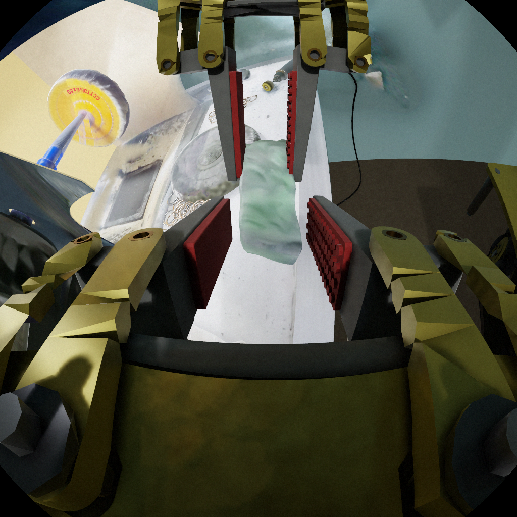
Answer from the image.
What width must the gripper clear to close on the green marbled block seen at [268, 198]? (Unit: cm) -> 3 centimeters
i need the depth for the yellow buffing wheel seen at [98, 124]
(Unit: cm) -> 25 centimeters
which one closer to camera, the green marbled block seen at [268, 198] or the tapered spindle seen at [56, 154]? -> the green marbled block
